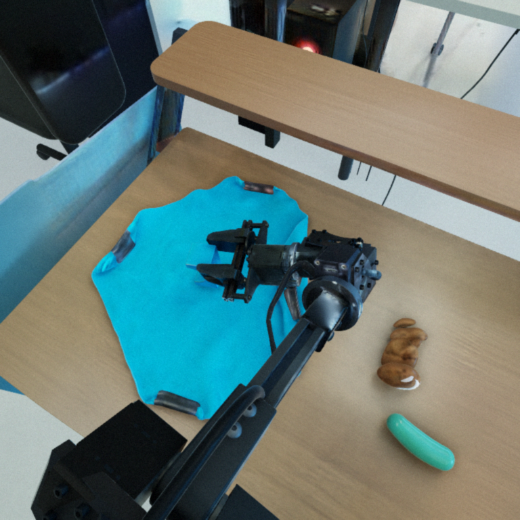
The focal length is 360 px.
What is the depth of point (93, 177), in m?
0.564
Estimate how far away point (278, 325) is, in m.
0.440
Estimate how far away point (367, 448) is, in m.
0.377
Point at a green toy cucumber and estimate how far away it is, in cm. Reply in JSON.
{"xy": [424, 450], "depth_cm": 35.3}
